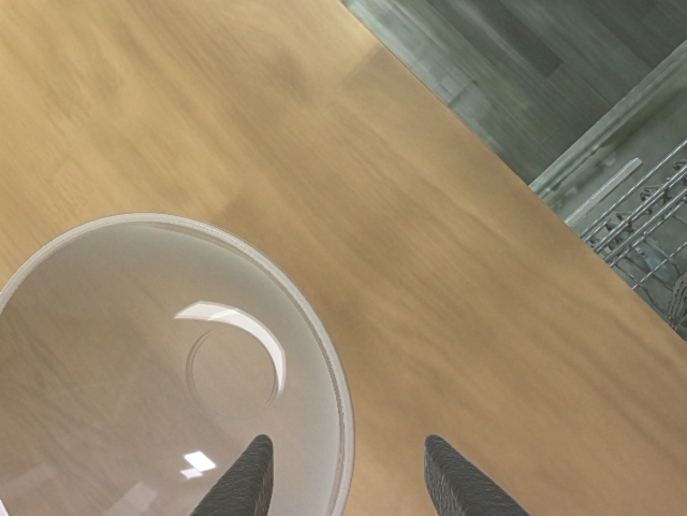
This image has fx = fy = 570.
What's the range from the camera to the dishwasher rack @ column 648, row 260? Reply in plain English. Answer: The depth of the dishwasher rack @ column 648, row 260 is 537mm.
Does point column 612, row 318 fall at a range of less than 100mm from the camera? Answer: No
Estimate how far from the lens point column 366, row 470 is. Reply in plain English. Answer: The z-distance from the camera to point column 366, row 470 is 288mm.
